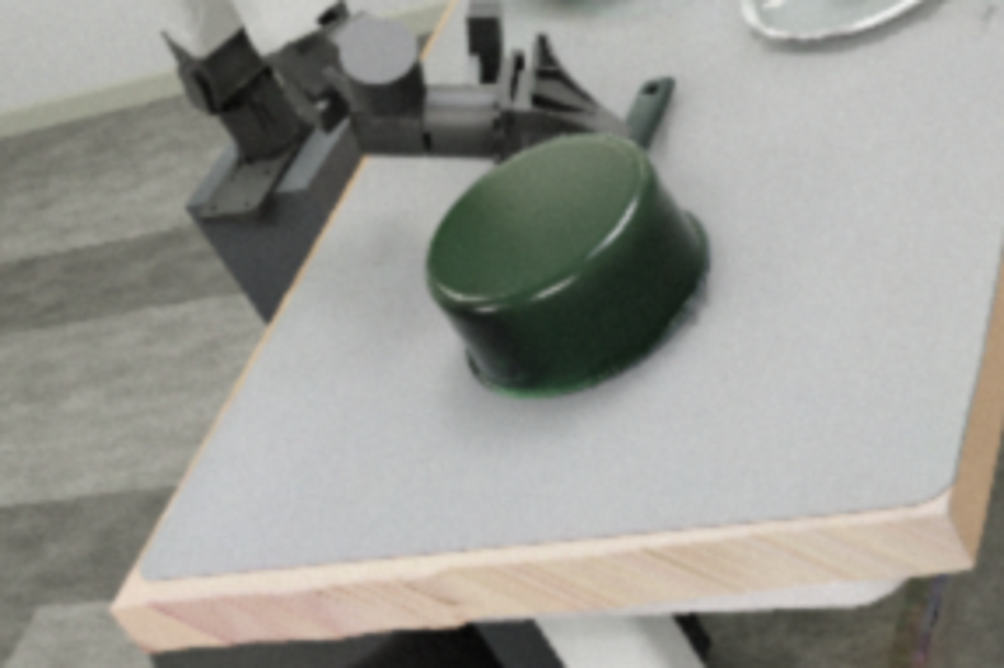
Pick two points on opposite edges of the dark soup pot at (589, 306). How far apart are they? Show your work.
Physical span ≈ 17.1 cm
Opposite edges: (454, 328), (678, 203)
Apparent span = √((678 - 454)² + (328 - 203)²) = 257 px
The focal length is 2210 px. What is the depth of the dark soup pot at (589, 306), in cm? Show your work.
Distance = focal length × physical span / apparent span = 2210 × 17.1 / 257 = 147.0 cm
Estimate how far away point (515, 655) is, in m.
2.261
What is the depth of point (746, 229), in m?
1.523
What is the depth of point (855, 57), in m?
1.625
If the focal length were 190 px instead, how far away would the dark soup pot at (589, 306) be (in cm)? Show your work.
Distance = focal length × physical span / apparent span = 190 × 17.1 / 257 = 12.6 cm
